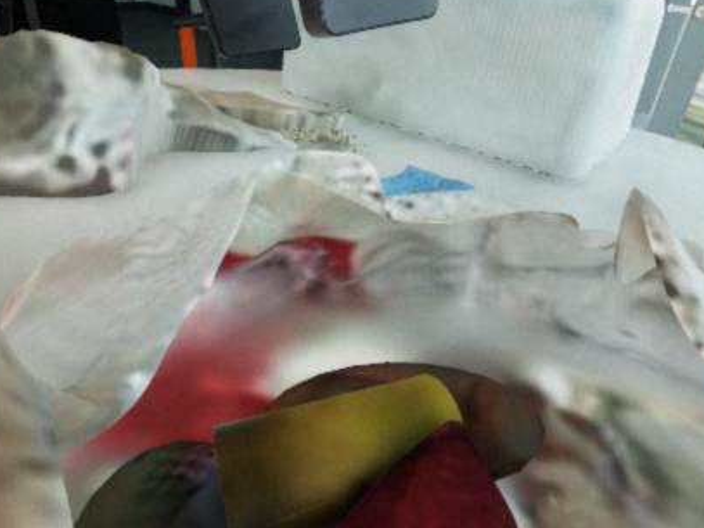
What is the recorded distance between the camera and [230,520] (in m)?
0.112

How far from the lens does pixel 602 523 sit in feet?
0.505

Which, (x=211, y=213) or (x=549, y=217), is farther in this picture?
(x=549, y=217)

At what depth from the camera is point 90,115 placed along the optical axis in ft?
1.080

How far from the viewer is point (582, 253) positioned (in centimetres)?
22.3

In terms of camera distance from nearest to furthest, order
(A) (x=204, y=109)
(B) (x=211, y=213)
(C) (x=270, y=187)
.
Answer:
1. (B) (x=211, y=213)
2. (C) (x=270, y=187)
3. (A) (x=204, y=109)

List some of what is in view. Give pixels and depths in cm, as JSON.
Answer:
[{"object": "beige cloth", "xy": [83, 104], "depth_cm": 32.9}]

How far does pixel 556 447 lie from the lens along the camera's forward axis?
0.588 feet

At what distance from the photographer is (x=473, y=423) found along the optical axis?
17.0 cm

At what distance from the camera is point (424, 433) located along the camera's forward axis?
0.448ft

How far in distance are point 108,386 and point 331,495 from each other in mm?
65

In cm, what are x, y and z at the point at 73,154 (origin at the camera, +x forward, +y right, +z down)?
(32.9, -16.9, -6.7)

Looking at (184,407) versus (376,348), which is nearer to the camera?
(184,407)

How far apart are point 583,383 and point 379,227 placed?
0.122 metres

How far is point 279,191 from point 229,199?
1.11 inches

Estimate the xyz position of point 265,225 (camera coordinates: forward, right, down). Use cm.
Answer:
(22.2, -3.7, -1.7)

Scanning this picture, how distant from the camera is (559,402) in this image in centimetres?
19.9

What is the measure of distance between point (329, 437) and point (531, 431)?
8.4 cm
